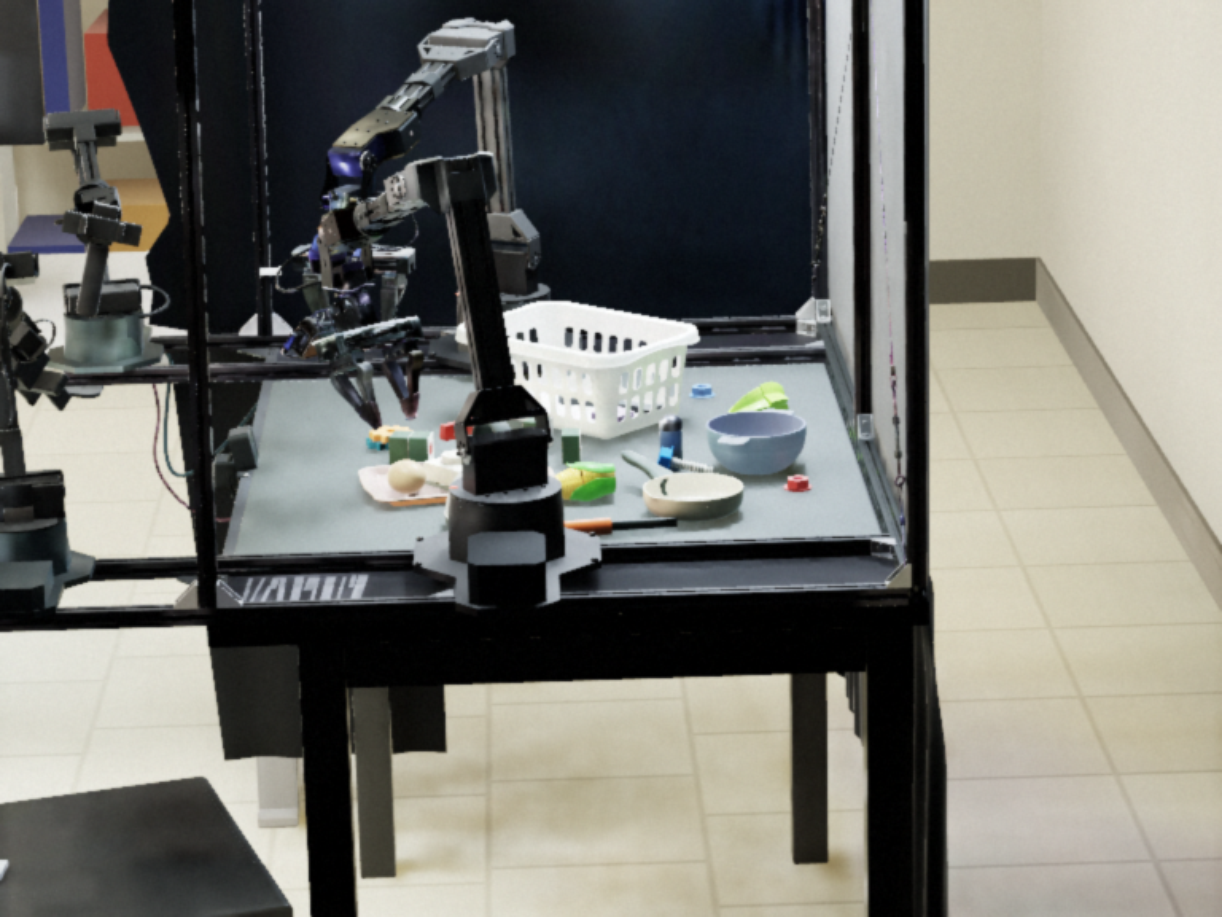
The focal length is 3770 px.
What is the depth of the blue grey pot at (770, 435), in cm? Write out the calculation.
Actual span ≈ 11.4 cm
Edge pixels: (708, 441), (804, 441)
Span in the image = 804 − 708 = 96 px
Distance = focal length × actual span / span in the image = 3770 × 11.4 / 96 = 447.7 cm
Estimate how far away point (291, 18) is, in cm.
505.0
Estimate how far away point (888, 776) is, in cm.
409.6
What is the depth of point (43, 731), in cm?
593.1
